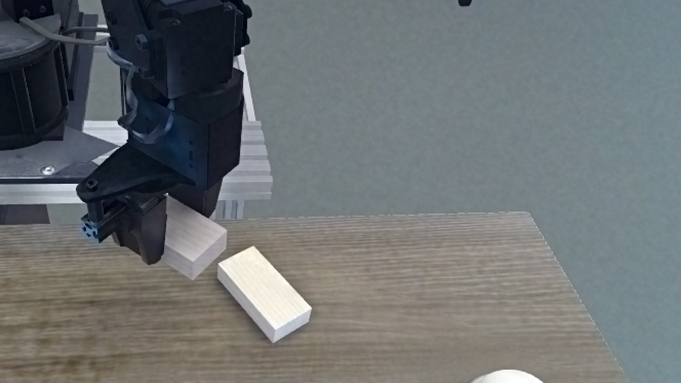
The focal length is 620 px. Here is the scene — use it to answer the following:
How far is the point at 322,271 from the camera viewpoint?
429mm

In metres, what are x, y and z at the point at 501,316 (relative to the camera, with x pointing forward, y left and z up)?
(0.429, -0.105, -0.083)

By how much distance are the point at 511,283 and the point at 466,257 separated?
0.04 metres

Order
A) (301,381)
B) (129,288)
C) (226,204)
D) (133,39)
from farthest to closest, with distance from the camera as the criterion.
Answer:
(226,204), (129,288), (301,381), (133,39)

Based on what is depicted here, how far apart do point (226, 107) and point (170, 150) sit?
34mm

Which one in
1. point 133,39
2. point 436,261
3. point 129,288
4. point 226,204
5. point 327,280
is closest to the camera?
point 133,39

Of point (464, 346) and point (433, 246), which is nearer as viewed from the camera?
point (464, 346)

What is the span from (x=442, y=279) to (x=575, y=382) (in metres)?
0.10

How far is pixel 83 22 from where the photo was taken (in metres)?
0.58

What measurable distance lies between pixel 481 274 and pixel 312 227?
12.4cm

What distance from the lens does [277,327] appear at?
0.37 metres

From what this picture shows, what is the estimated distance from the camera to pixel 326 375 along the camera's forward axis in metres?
0.37

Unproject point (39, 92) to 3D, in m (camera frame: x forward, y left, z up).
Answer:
(0.436, 0.221, 0.072)

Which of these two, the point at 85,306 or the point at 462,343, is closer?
the point at 85,306

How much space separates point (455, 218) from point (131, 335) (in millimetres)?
258

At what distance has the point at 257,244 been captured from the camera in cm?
43.5

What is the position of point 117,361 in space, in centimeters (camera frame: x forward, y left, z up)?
(34.9, 13.0, -9.9)

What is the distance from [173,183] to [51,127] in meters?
0.24

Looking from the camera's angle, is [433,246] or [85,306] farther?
[433,246]

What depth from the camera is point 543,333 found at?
1.394ft

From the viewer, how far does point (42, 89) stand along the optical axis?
437mm

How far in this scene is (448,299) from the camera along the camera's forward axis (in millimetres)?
431

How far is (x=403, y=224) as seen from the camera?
0.48 m
